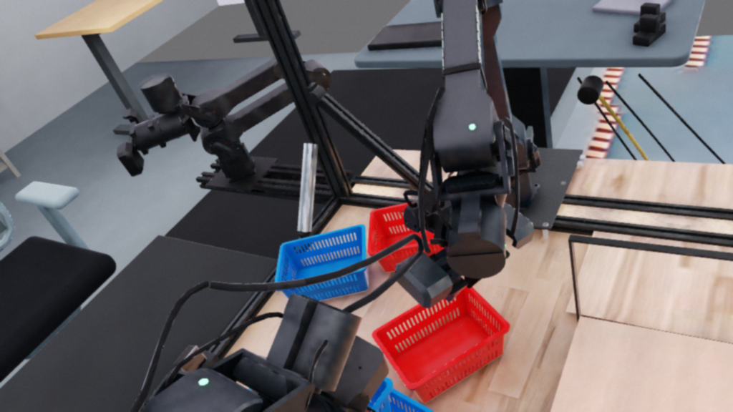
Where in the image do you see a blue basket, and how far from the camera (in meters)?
(292,257), 1.027 meters

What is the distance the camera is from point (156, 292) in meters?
1.10

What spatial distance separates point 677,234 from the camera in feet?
2.73

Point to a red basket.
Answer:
(456, 342)

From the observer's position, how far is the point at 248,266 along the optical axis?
1.08m

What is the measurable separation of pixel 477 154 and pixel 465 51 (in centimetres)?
12.2

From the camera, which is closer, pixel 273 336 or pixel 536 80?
pixel 273 336

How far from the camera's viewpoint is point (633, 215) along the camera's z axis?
35.13 inches

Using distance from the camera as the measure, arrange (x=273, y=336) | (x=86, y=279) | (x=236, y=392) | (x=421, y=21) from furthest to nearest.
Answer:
(x=86, y=279), (x=421, y=21), (x=273, y=336), (x=236, y=392)

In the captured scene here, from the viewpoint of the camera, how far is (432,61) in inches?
55.73

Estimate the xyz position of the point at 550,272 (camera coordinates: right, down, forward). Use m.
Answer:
(0.279, 0.101, 0.872)

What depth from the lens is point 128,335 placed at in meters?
1.02

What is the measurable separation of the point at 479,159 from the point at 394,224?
0.47 metres

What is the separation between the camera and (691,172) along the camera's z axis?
36.60 inches

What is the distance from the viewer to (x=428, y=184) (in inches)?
40.30

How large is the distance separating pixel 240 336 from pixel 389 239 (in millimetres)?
304

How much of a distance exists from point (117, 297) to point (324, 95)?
0.57 metres

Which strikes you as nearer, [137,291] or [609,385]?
[609,385]

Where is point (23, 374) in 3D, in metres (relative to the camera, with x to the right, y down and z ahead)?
(-0.609, 0.300, 1.024)
